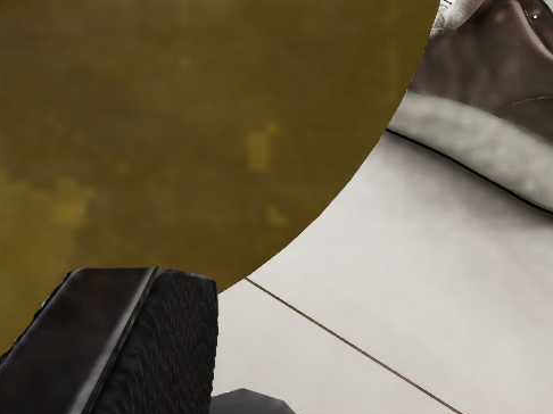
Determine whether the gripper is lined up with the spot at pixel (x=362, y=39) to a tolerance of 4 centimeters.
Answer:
yes
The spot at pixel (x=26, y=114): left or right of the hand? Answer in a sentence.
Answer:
For alignment with the spot at pixel (x=26, y=114), the direction of travel is left.
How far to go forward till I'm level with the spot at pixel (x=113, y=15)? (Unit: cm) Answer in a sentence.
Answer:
Moving straight along its axis, the tool tip reaches the level of the spot at pixel (x=113, y=15) after 9.1 centimeters.
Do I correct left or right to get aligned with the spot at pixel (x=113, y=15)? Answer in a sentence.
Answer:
To reach the spot at pixel (x=113, y=15), the hand has to go left.
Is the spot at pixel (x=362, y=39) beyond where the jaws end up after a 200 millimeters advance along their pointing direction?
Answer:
no
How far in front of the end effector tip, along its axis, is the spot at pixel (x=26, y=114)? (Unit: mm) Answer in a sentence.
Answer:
The fingertips would come level with the spot at pixel (x=26, y=114) after a forward move of 86 millimeters.
